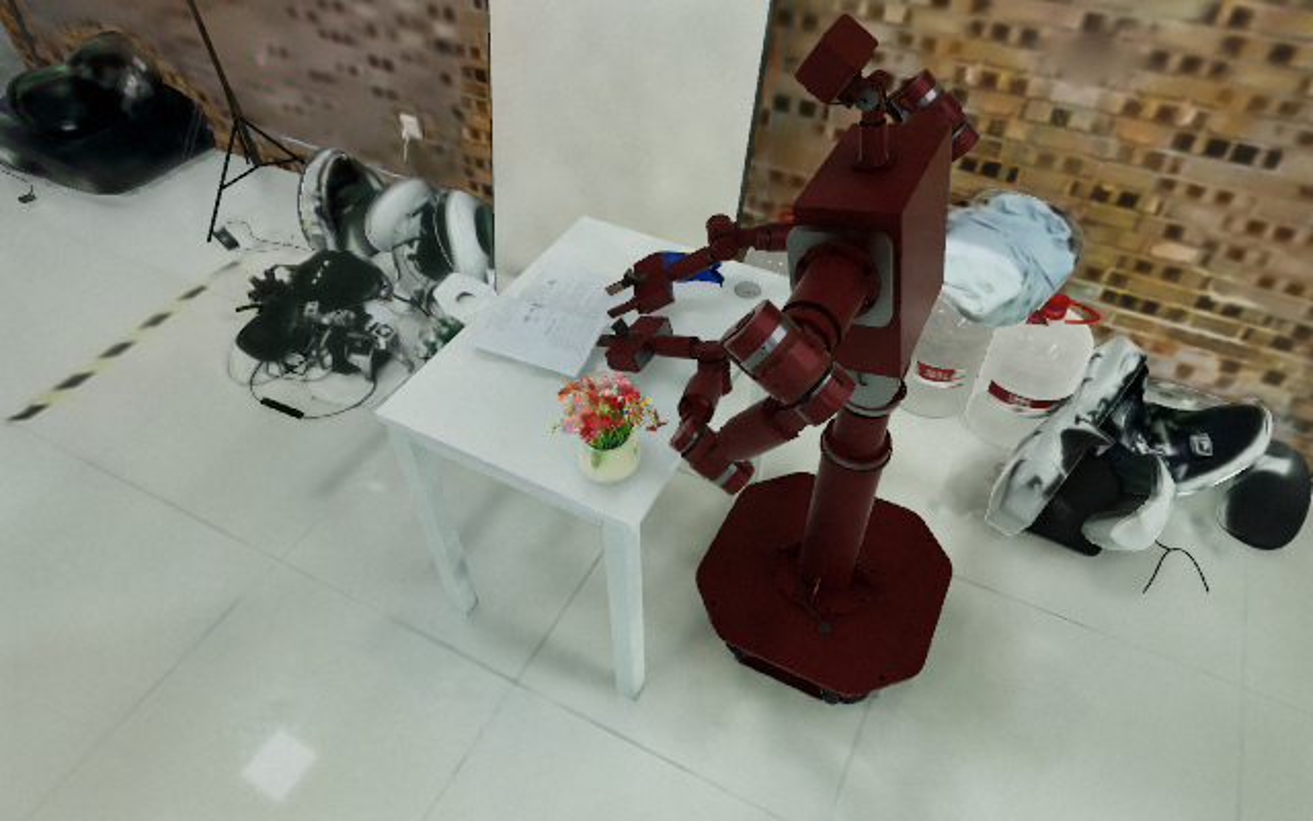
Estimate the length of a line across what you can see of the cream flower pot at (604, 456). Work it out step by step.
True size ~ 19.4 cm
Edge pixels: (577, 380), (637, 463)
Size in the image = sqrt((637 - 577)**2 + (463 - 380)**2) = 102 px
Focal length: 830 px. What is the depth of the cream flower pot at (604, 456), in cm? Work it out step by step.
Distance from the camera = focal length * true size / size in the image = 830 * 19.4 / 102 = 157.9 cm
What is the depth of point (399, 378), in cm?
285.8
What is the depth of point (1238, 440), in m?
2.368
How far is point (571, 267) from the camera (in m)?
2.011
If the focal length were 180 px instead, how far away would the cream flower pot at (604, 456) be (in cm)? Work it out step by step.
Distance from the camera = focal length * true size / size in the image = 180 * 19.4 / 102 = 34.2 cm
